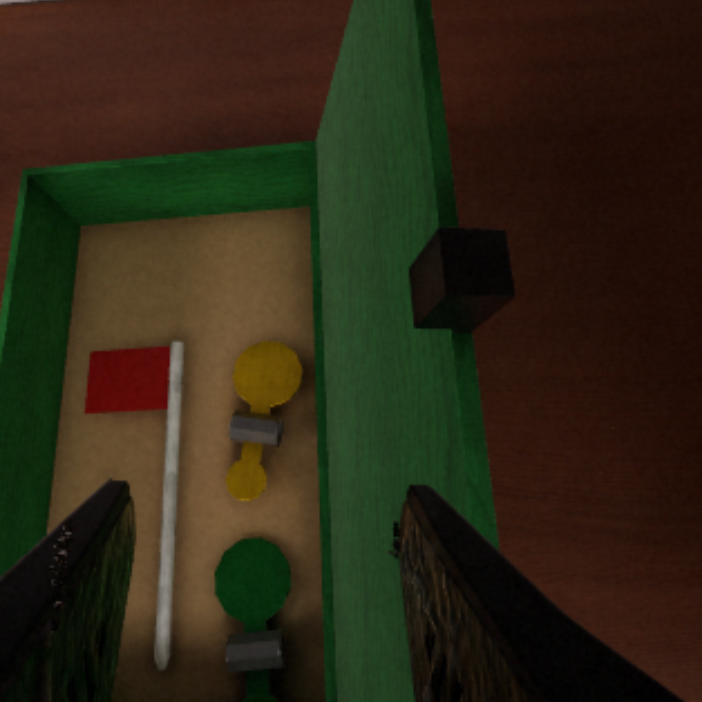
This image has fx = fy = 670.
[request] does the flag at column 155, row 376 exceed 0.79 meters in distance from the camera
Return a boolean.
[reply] False
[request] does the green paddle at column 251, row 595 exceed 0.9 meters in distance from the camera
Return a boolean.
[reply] False
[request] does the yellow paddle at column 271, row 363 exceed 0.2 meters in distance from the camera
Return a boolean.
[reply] True
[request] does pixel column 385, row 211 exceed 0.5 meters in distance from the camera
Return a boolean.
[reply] False
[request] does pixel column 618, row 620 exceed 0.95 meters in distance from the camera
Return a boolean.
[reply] False
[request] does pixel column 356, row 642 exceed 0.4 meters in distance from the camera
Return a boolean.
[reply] False
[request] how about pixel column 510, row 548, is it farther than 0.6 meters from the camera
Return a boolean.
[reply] False
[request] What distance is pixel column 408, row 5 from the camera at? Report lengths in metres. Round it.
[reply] 0.20
